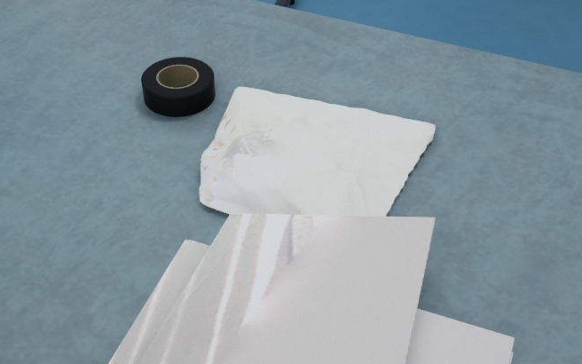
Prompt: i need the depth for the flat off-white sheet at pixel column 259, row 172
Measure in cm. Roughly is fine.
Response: About 62 cm

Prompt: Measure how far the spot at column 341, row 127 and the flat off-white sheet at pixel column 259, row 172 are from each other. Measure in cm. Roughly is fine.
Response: About 9 cm

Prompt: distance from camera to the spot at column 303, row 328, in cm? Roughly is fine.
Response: About 46 cm

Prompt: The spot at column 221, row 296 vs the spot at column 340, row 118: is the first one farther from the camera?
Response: Nope

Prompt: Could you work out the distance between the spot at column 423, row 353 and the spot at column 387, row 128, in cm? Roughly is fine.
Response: About 26 cm

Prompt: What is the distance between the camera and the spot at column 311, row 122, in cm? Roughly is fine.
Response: About 68 cm

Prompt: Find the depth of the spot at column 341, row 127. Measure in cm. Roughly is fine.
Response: About 68 cm

